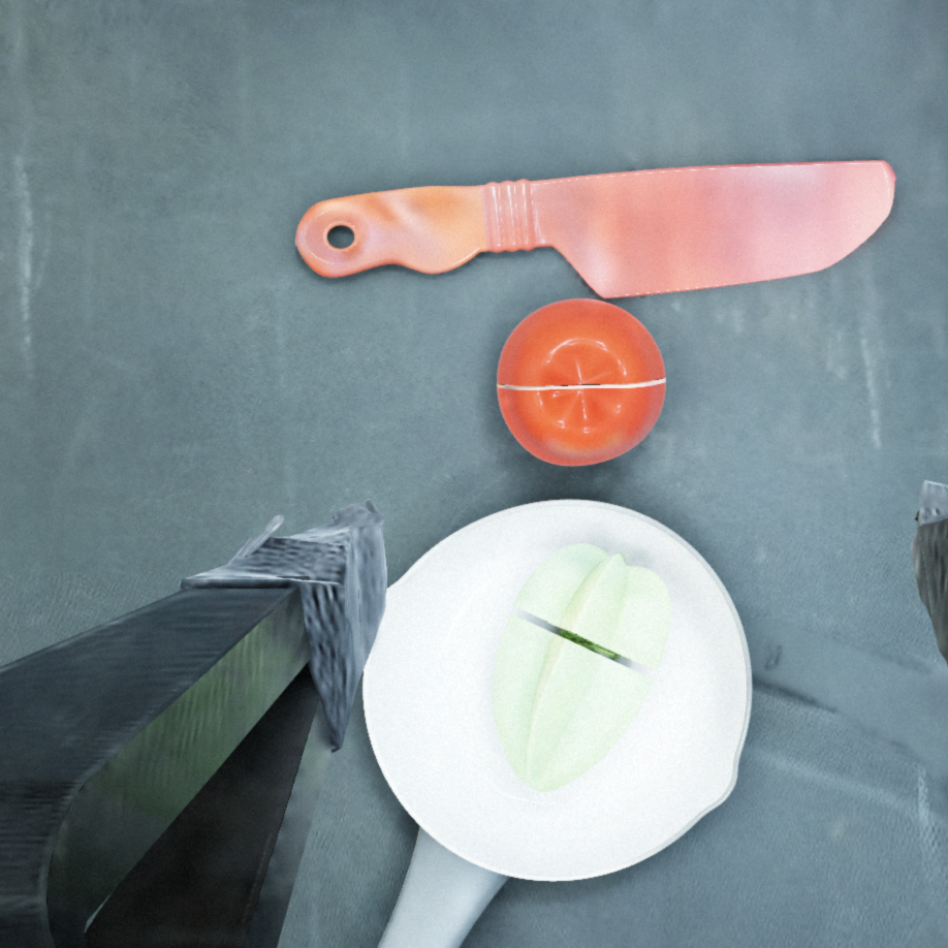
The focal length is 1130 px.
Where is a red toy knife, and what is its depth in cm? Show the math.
Location: (624, 219)
Edge pixels: (302, 258), (888, 214)
Span in the image = √((888 - 302)² + (258 - 214)²) = 588 px
Actual span ≈ 19.5 cm
Depth = focal length × actual span / span in the image = 1130 × 19.5 / 588 = 37.5 cm
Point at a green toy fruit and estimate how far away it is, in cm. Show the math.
Location: (575, 721)
Edge pixels: (492, 687), (615, 744)
Span in the image = √((615 - 492)² + (744 - 687)²) = 136 px
Actual span ≈ 4.3 cm
Depth = focal length × actual span / span in the image = 1130 × 4.3 / 136 = 35.7 cm
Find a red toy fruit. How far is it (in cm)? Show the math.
Location: (590, 327)
Edge pixels: (505, 343), (654, 339)
Span in the image = √((654 - 505)² + (343 - 339)²) = 149 px
Actual span ≈ 4.6 cm
Depth = focal length × actual span / span in the image = 1130 × 4.6 / 149 = 34.9 cm
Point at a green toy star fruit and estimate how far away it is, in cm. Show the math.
Location: (635, 607)
Edge pixels: (533, 572), (668, 626)
Span in the image = √((668 - 533)² + (626 - 572)²) = 145 px
Actual span ≈ 4.6 cm
Depth = focal length × actual span / span in the image = 1130 × 4.6 / 145 = 35.8 cm
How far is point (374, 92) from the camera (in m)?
0.38
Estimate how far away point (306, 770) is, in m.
0.12
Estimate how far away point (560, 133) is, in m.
0.38
